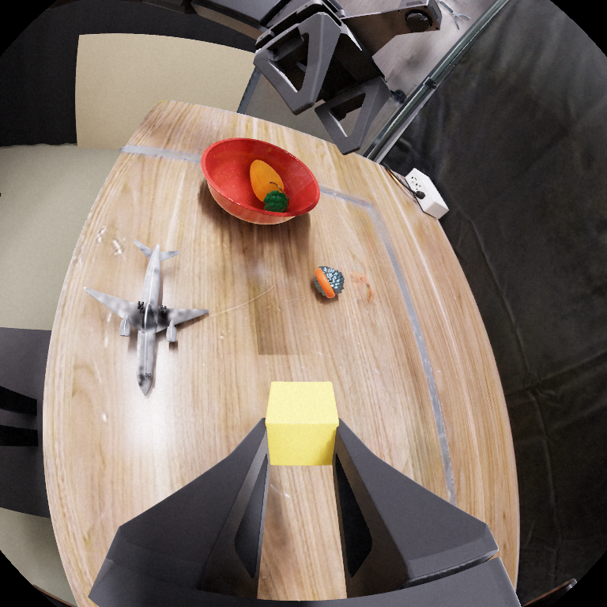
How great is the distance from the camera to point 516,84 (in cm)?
34.2

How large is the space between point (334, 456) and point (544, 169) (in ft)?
2.111

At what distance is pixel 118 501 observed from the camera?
0.141 meters

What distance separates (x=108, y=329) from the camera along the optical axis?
0.669 ft

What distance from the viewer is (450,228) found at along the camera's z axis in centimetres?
62.3

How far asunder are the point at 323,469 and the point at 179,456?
0.140m

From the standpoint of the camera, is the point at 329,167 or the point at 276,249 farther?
the point at 329,167

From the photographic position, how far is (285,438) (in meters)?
0.092

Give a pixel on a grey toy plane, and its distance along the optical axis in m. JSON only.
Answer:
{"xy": [147, 327], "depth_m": 0.199}

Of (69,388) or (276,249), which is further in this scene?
(276,249)

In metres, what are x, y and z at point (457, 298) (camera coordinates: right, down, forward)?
(0.323, -0.011, 0.504)

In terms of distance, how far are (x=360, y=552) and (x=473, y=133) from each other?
2.609 feet

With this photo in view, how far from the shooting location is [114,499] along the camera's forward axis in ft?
0.463

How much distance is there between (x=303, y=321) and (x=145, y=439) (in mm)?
207

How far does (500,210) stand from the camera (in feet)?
1.547

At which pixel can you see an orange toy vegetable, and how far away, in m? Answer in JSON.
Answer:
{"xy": [261, 171], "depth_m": 0.333}

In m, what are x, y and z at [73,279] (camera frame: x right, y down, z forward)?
(-0.233, -0.024, 0.202)

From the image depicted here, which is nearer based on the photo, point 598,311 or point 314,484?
point 314,484

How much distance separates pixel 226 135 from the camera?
0.412m

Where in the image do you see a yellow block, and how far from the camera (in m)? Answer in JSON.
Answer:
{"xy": [304, 429], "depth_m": 0.090}

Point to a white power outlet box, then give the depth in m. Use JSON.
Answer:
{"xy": [424, 185], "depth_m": 0.611}
